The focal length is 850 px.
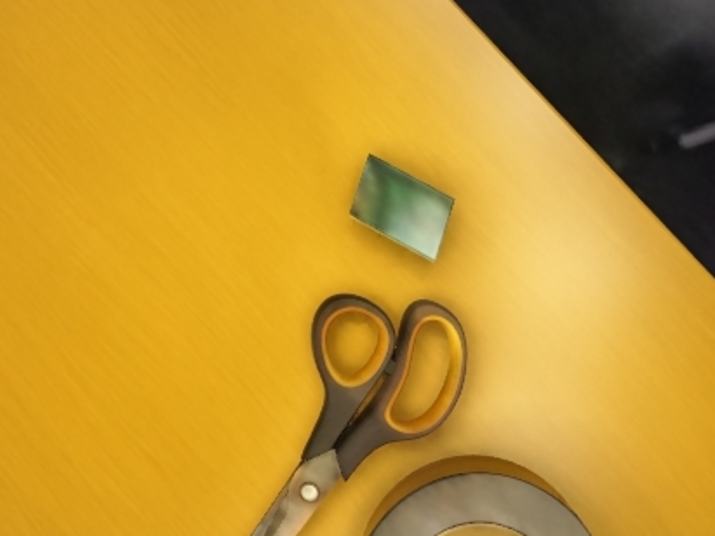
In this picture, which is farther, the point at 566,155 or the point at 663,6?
the point at 663,6

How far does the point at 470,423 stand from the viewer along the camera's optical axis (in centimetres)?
45.1

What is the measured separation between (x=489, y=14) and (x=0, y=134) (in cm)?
115.0

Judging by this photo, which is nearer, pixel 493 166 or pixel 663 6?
pixel 493 166

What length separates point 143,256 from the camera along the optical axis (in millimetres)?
463

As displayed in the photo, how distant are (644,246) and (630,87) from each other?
1.094 metres

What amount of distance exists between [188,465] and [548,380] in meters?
0.195

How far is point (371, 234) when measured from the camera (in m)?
0.458

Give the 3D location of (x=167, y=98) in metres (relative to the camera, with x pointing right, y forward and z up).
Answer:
(-0.105, 0.466, 0.094)

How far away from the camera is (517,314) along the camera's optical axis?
452mm

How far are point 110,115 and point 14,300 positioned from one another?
11.2cm

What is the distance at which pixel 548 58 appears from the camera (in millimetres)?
1460

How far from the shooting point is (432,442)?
451mm

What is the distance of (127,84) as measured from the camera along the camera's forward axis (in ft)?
1.535

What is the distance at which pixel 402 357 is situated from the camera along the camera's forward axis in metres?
0.442

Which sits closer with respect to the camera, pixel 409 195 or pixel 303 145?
pixel 409 195

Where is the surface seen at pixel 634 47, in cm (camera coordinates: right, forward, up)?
(48.7, 145.3, 38.7)
